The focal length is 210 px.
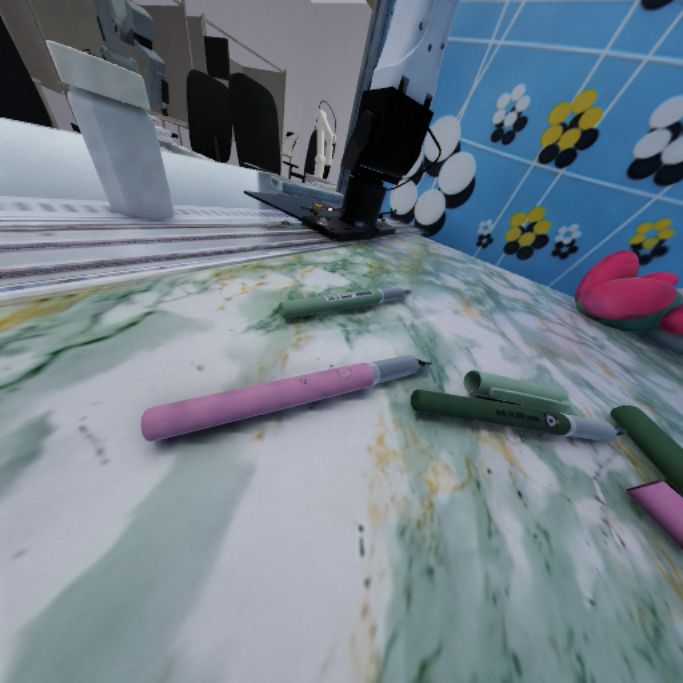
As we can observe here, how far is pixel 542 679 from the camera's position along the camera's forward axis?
4.8 centimetres

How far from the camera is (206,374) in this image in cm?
8.4

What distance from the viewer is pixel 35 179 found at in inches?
7.09

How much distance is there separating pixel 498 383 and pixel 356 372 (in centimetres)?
7.8

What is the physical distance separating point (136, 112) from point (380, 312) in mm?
219

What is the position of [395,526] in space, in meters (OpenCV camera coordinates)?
(0.016, 0.056, 0.062)

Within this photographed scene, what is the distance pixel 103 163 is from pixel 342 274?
0.189m

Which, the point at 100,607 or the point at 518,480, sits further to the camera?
the point at 518,480

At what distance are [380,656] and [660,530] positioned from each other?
0.125m

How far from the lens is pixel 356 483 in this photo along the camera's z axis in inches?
2.68

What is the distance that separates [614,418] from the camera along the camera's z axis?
0.128m

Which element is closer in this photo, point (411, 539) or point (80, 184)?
point (411, 539)

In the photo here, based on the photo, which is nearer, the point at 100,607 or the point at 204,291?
the point at 100,607

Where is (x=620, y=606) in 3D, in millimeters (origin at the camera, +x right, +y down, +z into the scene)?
(83, 79, 61)

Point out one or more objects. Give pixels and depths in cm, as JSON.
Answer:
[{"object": "pink pen cap", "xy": [670, 503], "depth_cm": 8.0}, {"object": "plush toy", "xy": [623, 307], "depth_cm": 26.7}, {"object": "light green pen cap", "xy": [492, 384], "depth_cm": 10.7}, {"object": "dark green pen cap", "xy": [634, 418], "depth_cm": 11.9}]

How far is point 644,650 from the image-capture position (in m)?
0.055

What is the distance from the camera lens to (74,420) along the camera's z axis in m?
0.062

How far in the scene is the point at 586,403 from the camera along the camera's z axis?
136 mm
